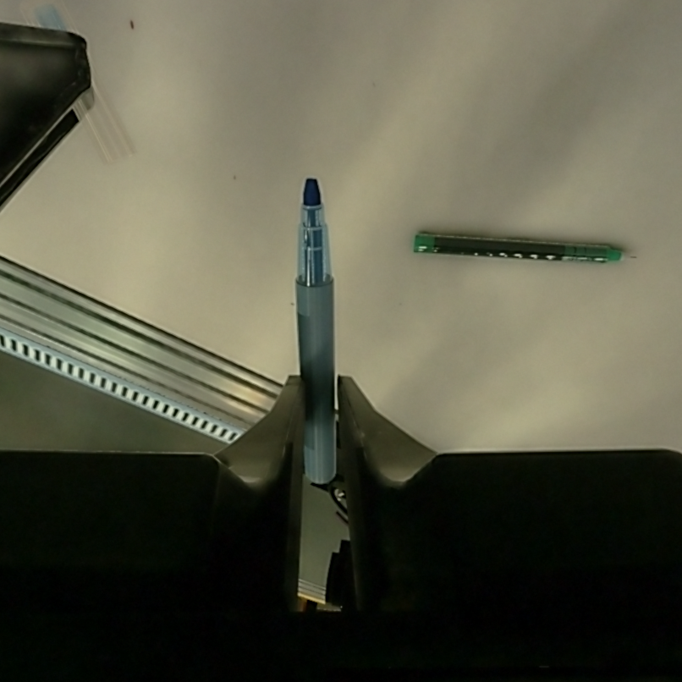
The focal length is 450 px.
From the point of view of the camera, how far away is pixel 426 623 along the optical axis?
1.05 inches

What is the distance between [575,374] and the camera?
34.2cm

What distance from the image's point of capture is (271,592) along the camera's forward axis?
0.067 m

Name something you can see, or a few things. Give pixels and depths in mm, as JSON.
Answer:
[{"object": "green pen", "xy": [569, 251], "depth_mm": 264}, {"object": "blue pen", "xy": [316, 237], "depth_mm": 116}]

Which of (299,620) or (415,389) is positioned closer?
(299,620)

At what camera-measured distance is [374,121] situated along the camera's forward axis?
0.238m

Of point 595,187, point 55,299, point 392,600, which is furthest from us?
point 55,299

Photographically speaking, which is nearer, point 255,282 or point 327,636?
point 327,636

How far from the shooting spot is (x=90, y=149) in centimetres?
26.8

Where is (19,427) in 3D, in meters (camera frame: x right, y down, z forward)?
(-0.407, 0.110, 0.538)

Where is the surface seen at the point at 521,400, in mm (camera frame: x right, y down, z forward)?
(147, 50, 371)

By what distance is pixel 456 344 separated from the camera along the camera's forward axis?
33.8 centimetres

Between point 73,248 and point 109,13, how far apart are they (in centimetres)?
16.2

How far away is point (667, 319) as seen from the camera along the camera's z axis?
297 mm

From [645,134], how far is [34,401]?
581 millimetres

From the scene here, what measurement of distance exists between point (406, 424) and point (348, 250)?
192 millimetres

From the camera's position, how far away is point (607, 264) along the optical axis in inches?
10.87

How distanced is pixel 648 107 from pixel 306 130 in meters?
0.161
